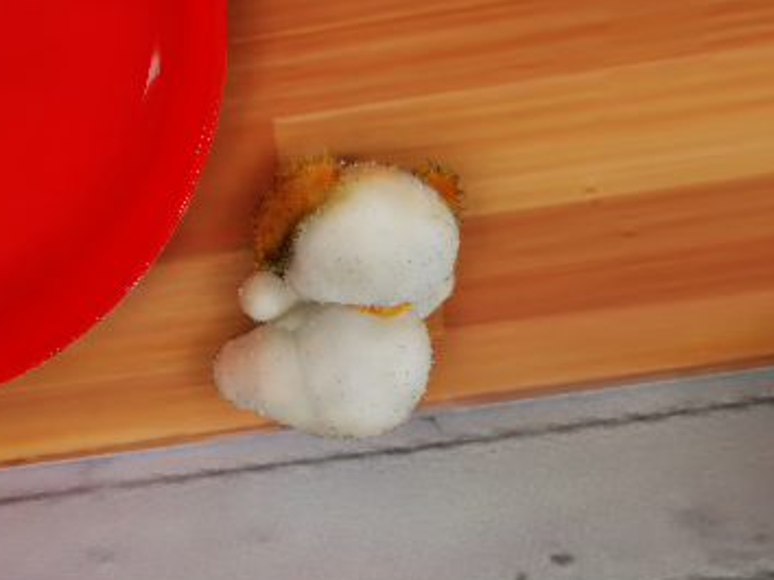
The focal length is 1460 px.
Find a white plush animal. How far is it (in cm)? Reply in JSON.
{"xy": [342, 244], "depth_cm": 28.2}
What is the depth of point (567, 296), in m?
0.330
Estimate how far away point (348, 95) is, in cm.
29.7
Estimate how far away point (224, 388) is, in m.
0.317
